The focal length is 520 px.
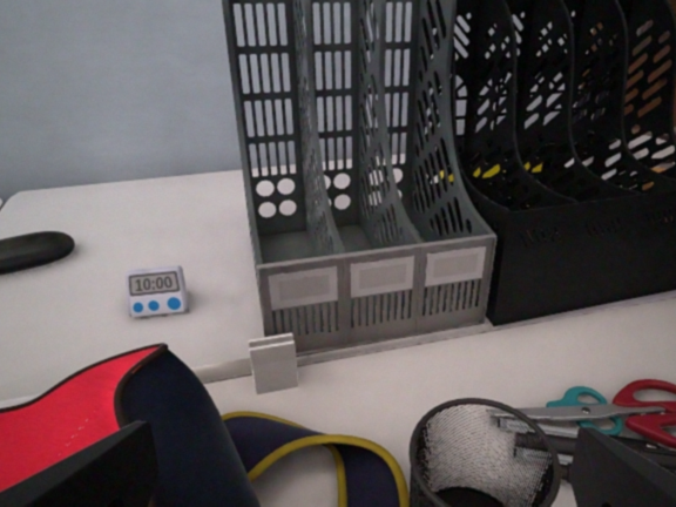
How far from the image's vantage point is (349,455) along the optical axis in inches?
16.26

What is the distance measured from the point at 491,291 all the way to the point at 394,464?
236 millimetres

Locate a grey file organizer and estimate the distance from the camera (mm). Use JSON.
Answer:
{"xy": [400, 291], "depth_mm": 511}

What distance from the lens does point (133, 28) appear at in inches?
31.34

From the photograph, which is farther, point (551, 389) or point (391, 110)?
point (391, 110)

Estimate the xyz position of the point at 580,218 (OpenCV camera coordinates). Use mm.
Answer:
(249, -35, 511)

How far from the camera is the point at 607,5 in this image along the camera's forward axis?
62.5cm

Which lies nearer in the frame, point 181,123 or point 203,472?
point 203,472

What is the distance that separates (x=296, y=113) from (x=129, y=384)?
1.410 ft

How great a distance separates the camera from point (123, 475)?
0.326 ft

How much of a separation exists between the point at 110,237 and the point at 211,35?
0.348m

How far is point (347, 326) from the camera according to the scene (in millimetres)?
519

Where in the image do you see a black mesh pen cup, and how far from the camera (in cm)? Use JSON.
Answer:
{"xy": [462, 497], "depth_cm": 38.4}

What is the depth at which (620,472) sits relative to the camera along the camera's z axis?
0.086 metres

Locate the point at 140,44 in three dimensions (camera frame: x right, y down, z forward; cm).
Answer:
(-29.7, -31.6, 80.8)

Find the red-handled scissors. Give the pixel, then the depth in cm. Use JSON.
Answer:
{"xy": [675, 409], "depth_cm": 43.0}

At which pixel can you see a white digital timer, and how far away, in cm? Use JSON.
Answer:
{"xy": [157, 282], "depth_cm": 58.0}

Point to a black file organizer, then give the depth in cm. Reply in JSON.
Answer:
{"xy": [616, 244], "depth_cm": 53.9}

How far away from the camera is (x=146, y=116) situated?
2.832 feet

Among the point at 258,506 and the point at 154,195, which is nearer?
the point at 258,506

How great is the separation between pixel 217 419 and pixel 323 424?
128 millimetres

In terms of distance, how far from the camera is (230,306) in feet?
1.967
